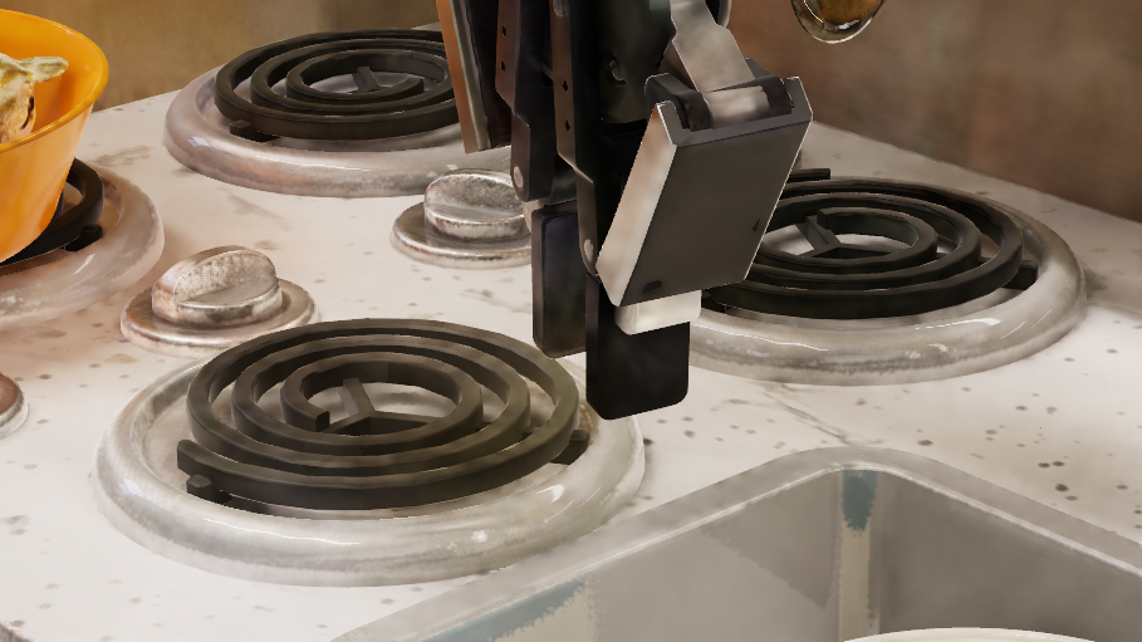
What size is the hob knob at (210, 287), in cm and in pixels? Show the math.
Physical span: about 3.5 cm
Edges: (152, 296), (276, 278)
Span in pixels = sqrt((276 - 152)^2 + (296 - 278)^2) = 125 px
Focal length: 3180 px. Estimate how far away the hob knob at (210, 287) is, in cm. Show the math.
Depth = focal length * physical span / span in pixels = 3180 * 3.5 / 125 = 89.0 cm
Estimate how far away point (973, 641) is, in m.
0.71
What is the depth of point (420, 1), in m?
1.13
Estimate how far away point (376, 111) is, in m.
0.99
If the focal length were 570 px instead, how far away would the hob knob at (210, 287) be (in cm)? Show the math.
Depth = focal length * physical span / span in pixels = 570 * 3.5 / 125 = 16.0 cm
